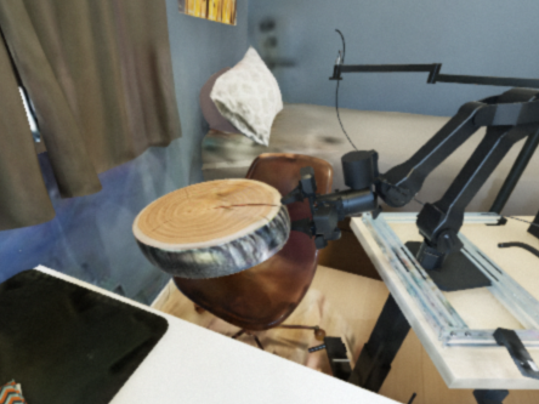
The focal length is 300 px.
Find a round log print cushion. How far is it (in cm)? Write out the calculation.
Pixel: (245, 229)
Edges: (139, 247), (287, 210)
Apparent size = sqrt((287 - 139)^2 + (247 - 210)^2) = 153 px
Physical size: about 32.6 cm
Depth = focal length * physical size / apparent size = 300 * 32.6 / 153 = 63.9 cm
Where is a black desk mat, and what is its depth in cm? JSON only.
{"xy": [69, 346], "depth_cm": 57.2}
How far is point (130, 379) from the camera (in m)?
0.519
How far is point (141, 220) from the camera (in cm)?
69.8
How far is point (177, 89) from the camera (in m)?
1.475
